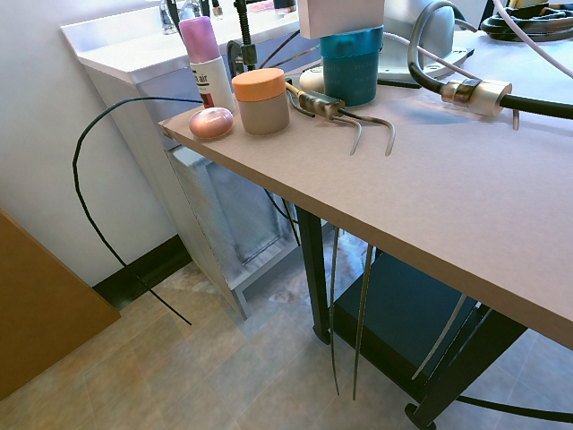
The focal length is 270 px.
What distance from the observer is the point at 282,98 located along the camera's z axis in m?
0.278

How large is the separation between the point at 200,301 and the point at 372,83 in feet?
3.502

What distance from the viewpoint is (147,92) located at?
483mm

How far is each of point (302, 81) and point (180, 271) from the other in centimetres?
112.5

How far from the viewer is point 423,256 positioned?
0.152 m

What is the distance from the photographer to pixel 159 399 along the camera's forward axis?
2.858ft

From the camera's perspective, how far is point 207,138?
307mm

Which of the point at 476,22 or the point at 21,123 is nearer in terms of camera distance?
the point at 21,123

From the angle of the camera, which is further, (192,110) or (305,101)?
(192,110)

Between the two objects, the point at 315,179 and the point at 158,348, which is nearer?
the point at 315,179

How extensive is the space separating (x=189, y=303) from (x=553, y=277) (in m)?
1.182

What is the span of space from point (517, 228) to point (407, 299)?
0.675 m

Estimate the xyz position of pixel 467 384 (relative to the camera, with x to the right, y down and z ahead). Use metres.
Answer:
(0.298, 0.279, 0.438)

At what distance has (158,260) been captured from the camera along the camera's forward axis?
3.897 feet

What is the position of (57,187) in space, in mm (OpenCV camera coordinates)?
(-718, -86, 836)

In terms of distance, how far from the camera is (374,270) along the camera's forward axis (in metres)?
0.835

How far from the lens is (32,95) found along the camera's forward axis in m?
0.714
